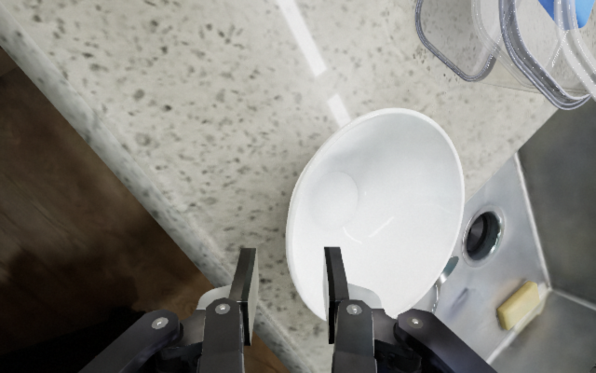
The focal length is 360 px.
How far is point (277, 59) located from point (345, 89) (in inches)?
2.10

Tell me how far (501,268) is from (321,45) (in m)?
0.611

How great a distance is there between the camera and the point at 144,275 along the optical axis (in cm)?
105.0

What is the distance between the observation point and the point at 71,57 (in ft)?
0.554

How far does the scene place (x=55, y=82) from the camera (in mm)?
170

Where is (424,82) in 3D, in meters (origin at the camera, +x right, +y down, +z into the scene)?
(0.097, -0.080, 0.276)

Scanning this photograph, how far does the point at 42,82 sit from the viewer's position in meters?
0.169

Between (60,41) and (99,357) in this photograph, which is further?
(60,41)

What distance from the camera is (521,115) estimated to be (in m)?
0.342

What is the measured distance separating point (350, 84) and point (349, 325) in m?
0.175

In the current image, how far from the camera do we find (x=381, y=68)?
0.254 metres

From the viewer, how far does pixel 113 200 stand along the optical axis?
969mm

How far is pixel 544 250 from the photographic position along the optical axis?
711 millimetres

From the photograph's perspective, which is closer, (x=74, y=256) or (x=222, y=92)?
(x=222, y=92)

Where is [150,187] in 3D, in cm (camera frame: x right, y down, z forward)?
(-8.2, 0.1, 19.9)

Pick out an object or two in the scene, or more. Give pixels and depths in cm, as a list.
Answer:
- yellow sponge (518, 310): 68.6 cm

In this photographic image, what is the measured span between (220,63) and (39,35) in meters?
0.083

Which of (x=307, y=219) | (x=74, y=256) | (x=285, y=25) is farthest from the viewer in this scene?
(x=74, y=256)
